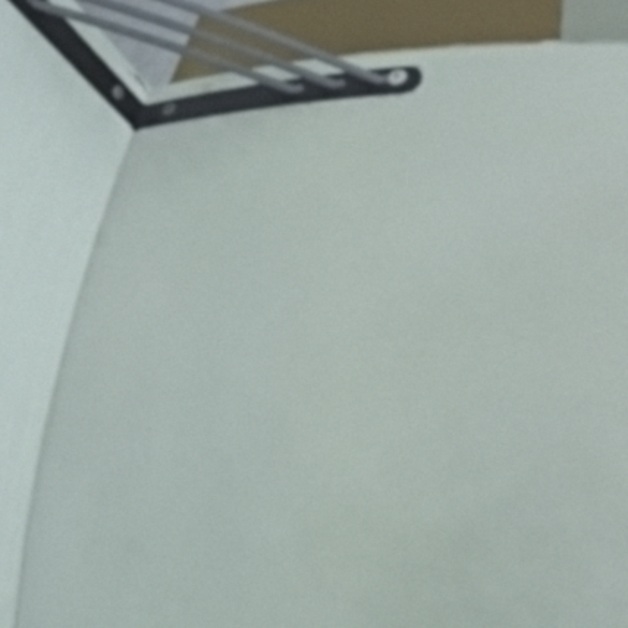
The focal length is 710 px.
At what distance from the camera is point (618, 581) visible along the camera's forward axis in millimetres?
224

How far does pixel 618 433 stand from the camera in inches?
9.68

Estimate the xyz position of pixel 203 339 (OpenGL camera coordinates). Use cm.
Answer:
(-5.4, -1.1, -34.2)

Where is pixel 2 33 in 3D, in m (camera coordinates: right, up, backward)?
(-0.165, 0.146, -0.327)

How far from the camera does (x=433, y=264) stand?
307 millimetres

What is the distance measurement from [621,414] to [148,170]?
29.5 centimetres

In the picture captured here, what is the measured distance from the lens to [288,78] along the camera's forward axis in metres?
0.393

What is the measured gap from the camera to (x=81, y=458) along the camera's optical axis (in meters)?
0.348

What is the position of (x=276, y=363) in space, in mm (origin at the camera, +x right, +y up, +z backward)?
(-17, -22, -319)

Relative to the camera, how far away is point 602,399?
0.831ft

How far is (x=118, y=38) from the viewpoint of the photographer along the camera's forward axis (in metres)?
1.840

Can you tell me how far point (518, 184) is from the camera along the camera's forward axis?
0.306 meters

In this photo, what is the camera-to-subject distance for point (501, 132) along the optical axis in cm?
32.1
